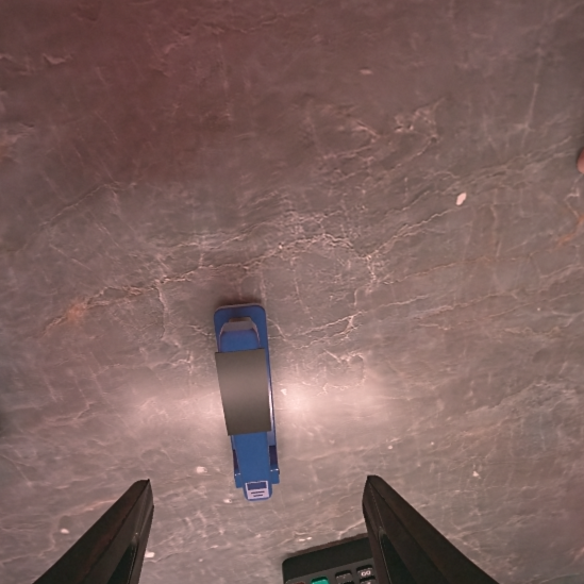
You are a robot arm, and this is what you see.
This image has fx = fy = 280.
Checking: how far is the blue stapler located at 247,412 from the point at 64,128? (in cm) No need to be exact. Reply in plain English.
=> Approximately 20 cm.
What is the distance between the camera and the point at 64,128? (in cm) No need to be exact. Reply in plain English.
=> That's 16 cm.
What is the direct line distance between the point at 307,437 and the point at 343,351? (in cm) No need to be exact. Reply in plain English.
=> My estimate is 8 cm.
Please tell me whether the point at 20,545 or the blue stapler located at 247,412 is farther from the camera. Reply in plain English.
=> Farther: the point at 20,545
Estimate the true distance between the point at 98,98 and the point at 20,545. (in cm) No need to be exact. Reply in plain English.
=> Roughly 37 cm.
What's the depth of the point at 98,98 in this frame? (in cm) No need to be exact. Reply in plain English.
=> Around 16 cm.
